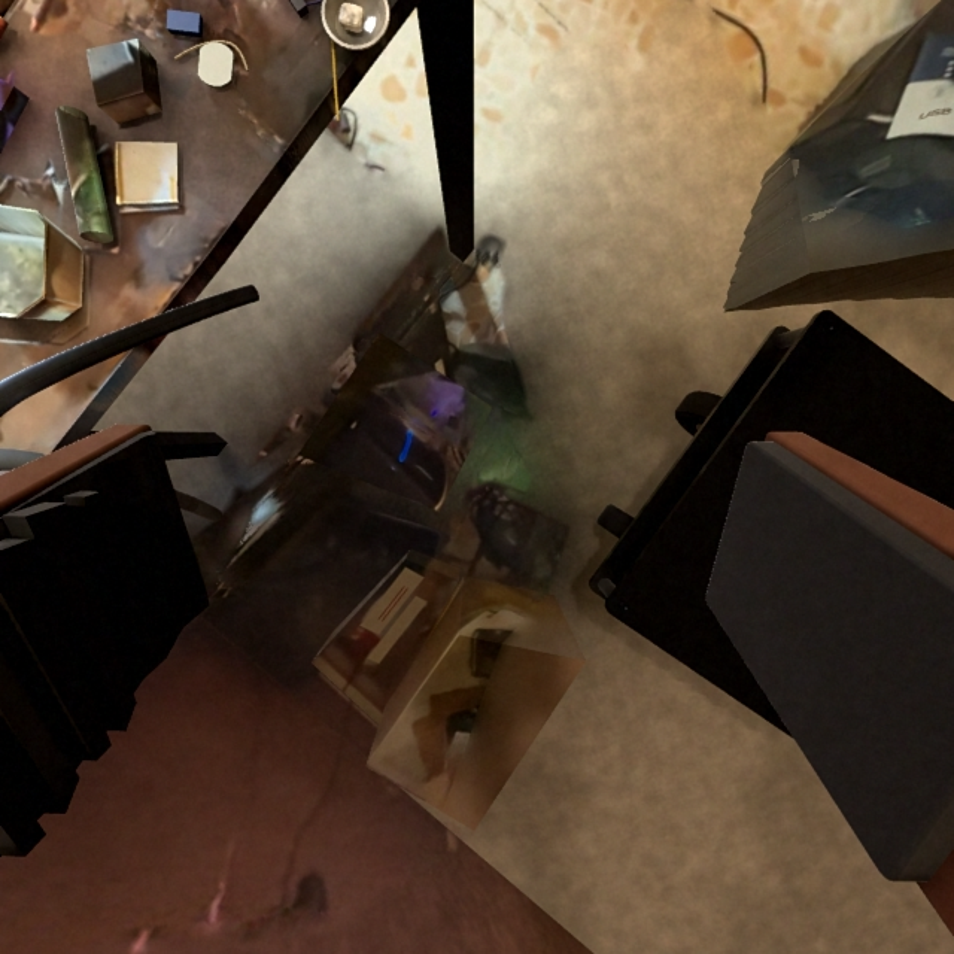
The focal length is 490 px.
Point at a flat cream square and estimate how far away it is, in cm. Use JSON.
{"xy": [134, 184], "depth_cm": 28.6}
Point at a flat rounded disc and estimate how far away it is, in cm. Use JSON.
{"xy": [213, 70], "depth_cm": 28.0}
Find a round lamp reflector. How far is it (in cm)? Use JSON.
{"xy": [365, 17], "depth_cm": 27.9}
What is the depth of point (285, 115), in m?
0.285
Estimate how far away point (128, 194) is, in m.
0.286
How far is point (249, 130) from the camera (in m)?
0.286
